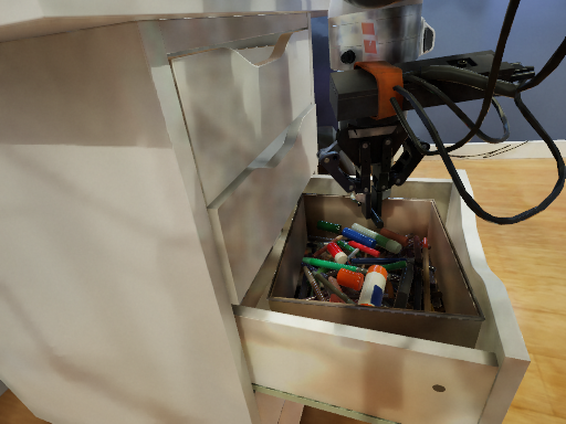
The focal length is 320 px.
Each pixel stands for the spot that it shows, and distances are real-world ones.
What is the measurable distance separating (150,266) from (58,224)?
93 mm

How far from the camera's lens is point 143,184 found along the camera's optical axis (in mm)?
220

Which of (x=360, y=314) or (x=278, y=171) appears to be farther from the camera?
(x=278, y=171)

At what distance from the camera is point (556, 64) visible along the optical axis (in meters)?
0.199

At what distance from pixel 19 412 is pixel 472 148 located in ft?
6.320

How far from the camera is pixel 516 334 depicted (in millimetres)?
239

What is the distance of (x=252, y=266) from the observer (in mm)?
310

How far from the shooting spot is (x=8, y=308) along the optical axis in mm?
418

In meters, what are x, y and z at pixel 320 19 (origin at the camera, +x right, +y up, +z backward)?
(0.169, 0.880, -1.450)

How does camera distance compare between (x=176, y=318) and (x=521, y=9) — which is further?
(x=521, y=9)

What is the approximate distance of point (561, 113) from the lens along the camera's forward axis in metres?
1.438

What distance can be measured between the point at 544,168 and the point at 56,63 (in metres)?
1.831

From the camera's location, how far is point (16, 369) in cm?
55.5

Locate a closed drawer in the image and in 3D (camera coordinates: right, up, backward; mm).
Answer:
[241,82], at (-35, 111, -271)

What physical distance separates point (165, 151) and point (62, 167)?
99 mm

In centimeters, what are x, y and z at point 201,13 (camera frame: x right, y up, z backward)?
(-4.7, 11.5, -18.5)

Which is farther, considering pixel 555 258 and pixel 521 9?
pixel 521 9

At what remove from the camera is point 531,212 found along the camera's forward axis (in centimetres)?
20.8
